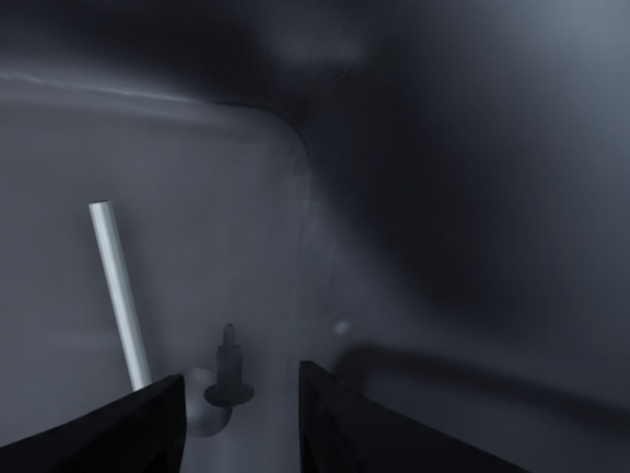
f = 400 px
Query: Distance of the dark grey clip located at 234,393 from the lens?
Result: Depth: 89 mm.
Query: What's the as-the-crow-flies distance from the spot at 112,225 to the dark grey clip located at 234,393?
Result: I'd say 45 mm.
Query: Judging from the image, how far is the spot at 130,348 from the spot at 133,393?
Result: The distance is about 23 mm.
Query: distance from camera to the spot at 112,225?
Result: Close to 78 mm.
Query: distance the spot at 235,381 and the spot at 104,208
Result: roughly 47 mm
Query: what's the real distance the spot at 319,413 to the spot at 316,383
Result: About 10 mm, straight-line.
